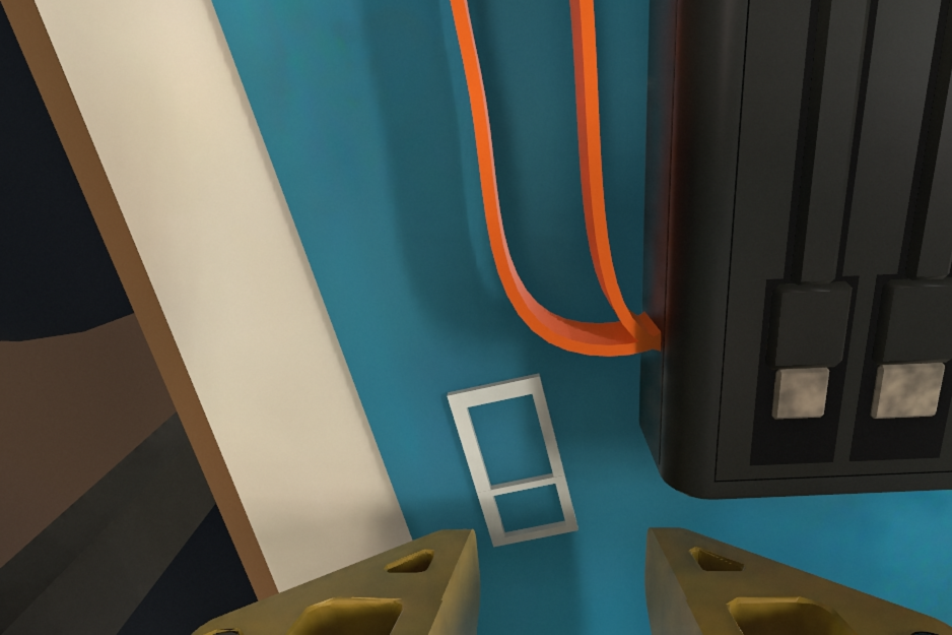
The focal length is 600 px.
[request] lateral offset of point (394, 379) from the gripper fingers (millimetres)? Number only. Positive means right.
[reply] -27
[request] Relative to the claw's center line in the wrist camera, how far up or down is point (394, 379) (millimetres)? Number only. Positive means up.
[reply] 22
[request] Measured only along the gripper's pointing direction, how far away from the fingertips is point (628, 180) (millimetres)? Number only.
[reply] 20
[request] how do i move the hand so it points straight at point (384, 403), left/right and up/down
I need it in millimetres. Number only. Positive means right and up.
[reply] [-29, 17]
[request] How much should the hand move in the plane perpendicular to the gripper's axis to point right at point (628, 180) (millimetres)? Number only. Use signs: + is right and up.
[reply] [9, 53]
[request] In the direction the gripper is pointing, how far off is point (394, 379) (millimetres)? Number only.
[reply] 15
